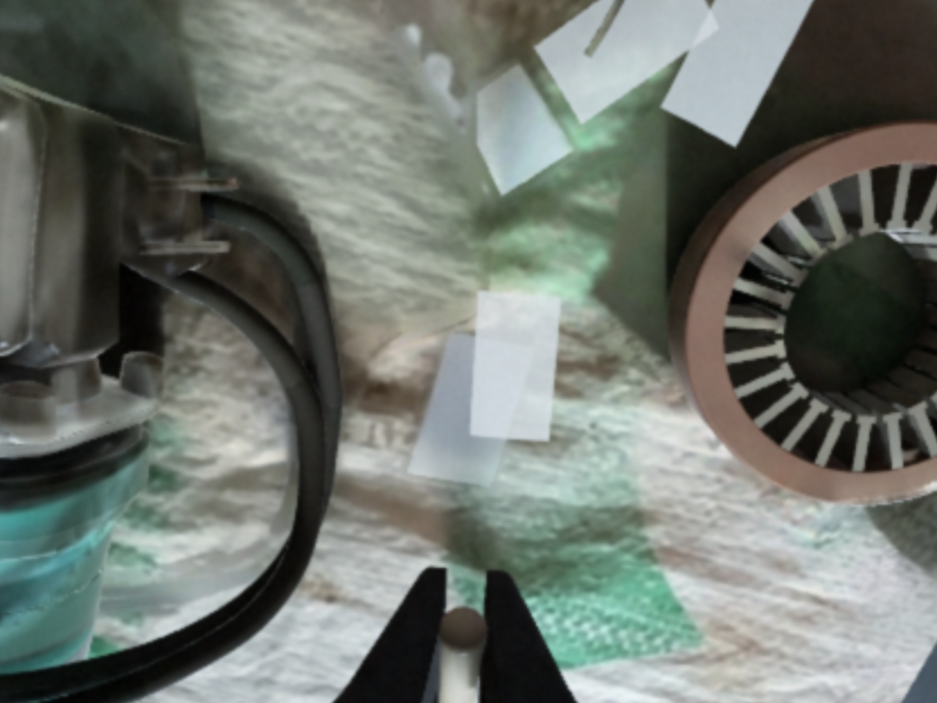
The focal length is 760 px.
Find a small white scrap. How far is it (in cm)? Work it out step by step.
Position in the image: (514, 113)
Endpoints: (484, 87), (538, 171)
Size in the image = √((538 − 484)² + (171 − 87)²) = 100 px
True size ≈ 2.5 cm
Depth = focal length × true size / size in the image = 760 × 2.5 / 100 = 19.0 cm
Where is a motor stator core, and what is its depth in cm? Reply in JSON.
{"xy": [895, 181], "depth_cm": 17.3}
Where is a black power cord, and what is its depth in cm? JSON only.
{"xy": [154, 208], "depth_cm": 18.3}
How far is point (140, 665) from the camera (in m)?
0.180
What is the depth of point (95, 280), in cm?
16.7
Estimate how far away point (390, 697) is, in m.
0.071
